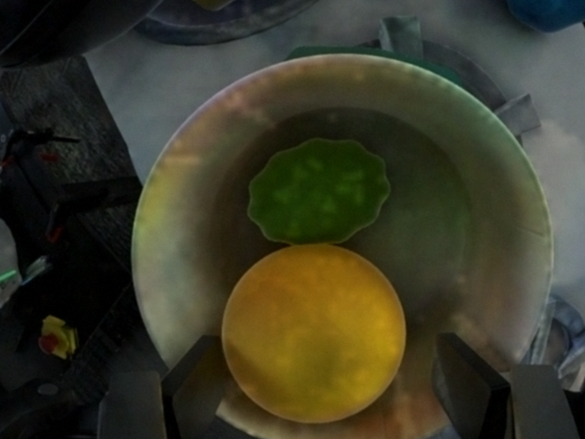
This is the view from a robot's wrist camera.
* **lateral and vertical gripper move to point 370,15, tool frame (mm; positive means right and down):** [25, -152]
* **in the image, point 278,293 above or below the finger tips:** above
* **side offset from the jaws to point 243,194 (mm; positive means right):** -35
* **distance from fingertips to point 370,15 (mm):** 164
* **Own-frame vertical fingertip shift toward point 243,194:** up
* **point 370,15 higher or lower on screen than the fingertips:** higher
